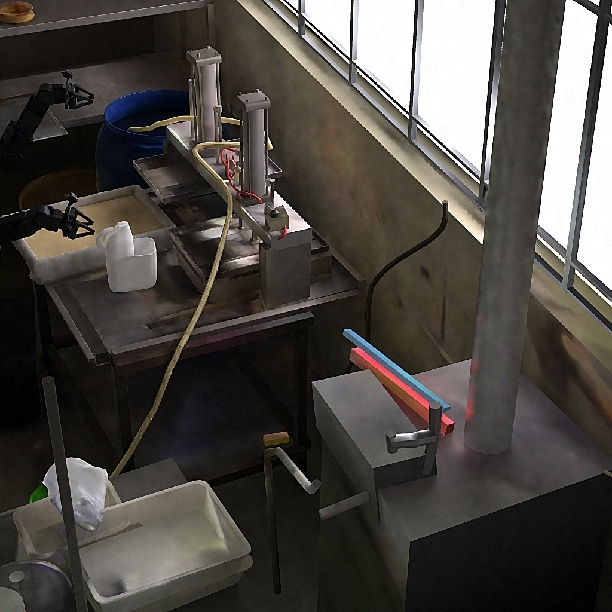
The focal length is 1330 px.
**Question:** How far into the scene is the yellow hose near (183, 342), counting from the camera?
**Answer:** 14.1 feet

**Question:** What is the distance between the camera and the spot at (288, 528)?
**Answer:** 15.6 feet

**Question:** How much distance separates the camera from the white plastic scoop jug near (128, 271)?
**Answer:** 14.9 feet

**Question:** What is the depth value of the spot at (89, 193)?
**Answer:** 20.4 feet

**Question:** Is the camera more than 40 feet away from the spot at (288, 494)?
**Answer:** no

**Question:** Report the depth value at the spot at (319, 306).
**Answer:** 14.9 feet

